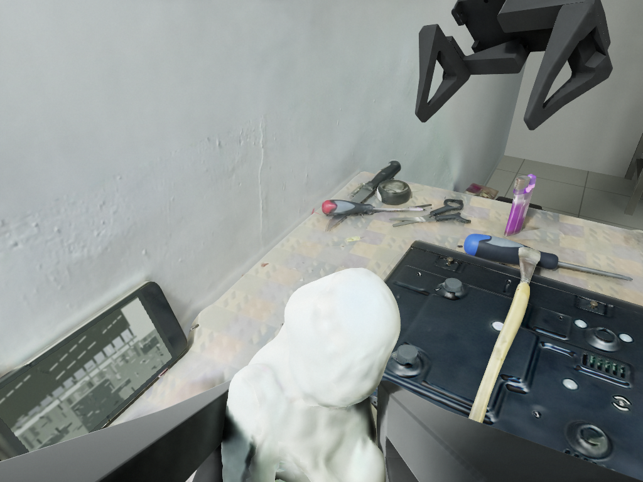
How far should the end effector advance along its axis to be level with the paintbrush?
21.0 cm
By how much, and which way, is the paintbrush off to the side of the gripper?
13.8 cm to the right
